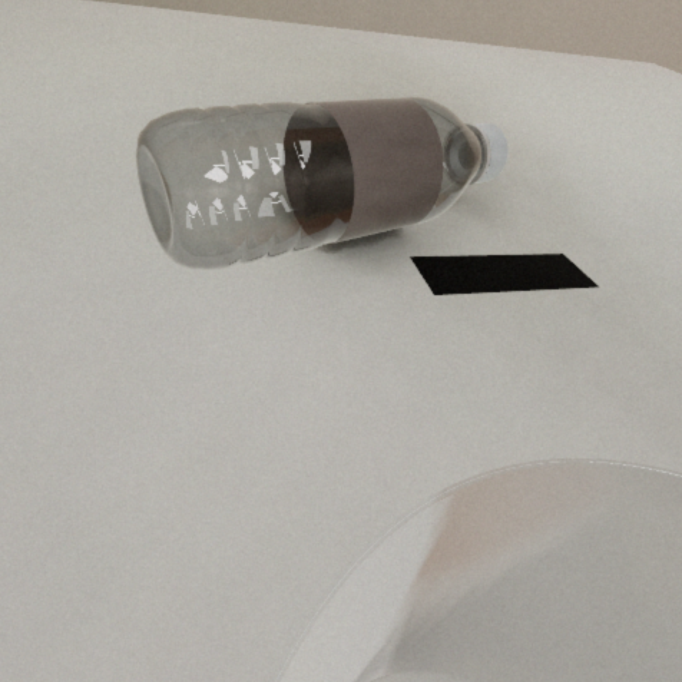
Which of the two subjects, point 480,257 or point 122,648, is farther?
point 480,257

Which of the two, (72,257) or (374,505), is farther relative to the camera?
(72,257)

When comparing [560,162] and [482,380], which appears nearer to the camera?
[482,380]

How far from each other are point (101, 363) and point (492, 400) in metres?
0.127

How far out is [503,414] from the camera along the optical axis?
0.497ft

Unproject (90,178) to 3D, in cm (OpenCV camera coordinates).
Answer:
(-12.4, -8.1, 22.8)

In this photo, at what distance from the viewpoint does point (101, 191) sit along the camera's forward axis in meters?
0.220

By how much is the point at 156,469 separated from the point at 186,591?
32 mm

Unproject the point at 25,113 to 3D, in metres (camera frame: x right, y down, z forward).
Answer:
(-0.189, -0.137, 0.273)

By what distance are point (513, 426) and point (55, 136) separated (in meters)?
0.280

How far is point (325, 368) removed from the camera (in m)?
0.156

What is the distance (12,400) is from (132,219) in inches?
4.05

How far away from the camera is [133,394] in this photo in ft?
0.453

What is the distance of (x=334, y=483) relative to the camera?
0.126 m

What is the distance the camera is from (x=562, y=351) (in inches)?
7.03

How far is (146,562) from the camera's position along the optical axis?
106 millimetres

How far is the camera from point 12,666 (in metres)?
0.090
